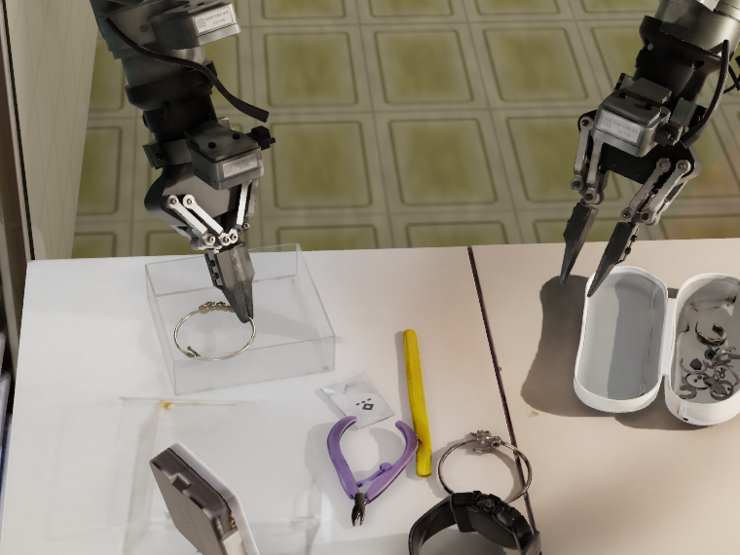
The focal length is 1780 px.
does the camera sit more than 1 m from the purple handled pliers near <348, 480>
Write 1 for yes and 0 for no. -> 1
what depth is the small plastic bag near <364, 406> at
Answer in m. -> 1.30 m
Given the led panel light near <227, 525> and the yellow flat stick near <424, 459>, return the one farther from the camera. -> the yellow flat stick
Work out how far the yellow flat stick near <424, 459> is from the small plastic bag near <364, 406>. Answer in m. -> 0.07 m
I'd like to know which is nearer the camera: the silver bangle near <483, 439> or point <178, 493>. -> point <178, 493>
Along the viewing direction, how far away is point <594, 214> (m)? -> 1.31 m
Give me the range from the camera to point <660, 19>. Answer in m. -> 1.25 m
